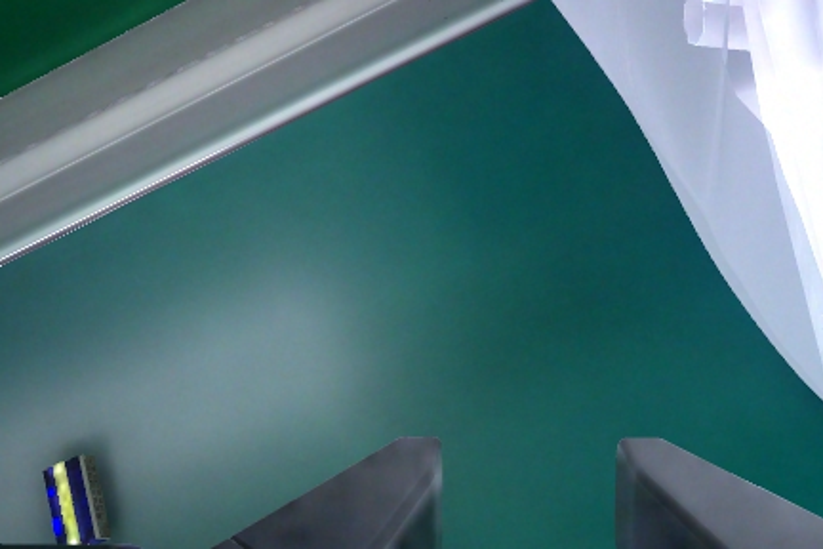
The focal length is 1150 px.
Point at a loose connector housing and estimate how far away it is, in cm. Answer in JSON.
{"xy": [73, 508], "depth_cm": 28.1}
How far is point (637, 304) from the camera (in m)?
0.260
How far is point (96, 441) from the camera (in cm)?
29.1
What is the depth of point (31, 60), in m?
0.338
